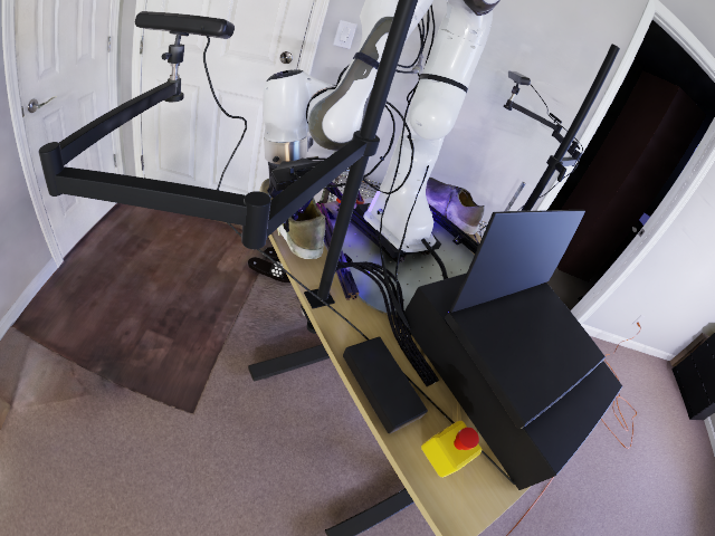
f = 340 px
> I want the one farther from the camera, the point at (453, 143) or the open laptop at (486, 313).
The point at (453, 143), I'd say.
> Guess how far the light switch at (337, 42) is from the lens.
Somewhere near 1.287 meters.
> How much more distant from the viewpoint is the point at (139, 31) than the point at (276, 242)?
The point at (139, 31) is farther by 0.417 meters.
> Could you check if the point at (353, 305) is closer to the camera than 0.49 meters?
No
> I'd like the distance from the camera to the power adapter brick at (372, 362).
0.623 meters from the camera.
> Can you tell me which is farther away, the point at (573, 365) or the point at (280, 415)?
the point at (280, 415)
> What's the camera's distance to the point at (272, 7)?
Its depth is about 1.201 meters.
